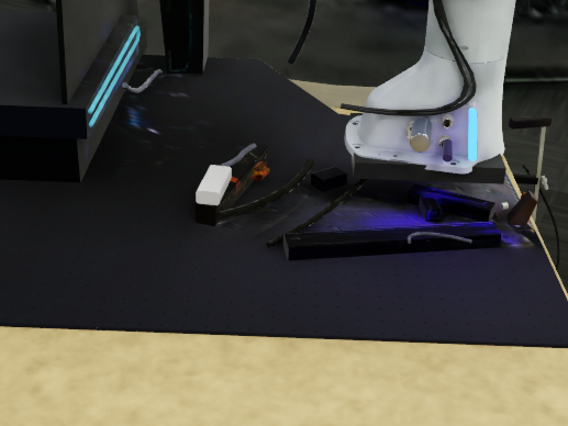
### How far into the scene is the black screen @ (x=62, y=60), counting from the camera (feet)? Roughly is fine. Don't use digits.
Four feet.

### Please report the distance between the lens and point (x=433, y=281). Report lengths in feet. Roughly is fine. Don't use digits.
Four feet.

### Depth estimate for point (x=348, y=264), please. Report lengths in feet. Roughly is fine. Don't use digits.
Four feet.

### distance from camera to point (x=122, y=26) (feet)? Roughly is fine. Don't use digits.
Five feet.

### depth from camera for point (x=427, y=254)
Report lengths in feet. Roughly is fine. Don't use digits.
Four feet.

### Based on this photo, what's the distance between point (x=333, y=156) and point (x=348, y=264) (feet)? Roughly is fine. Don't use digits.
One foot.

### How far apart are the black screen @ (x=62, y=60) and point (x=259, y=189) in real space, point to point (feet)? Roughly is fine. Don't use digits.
One foot.

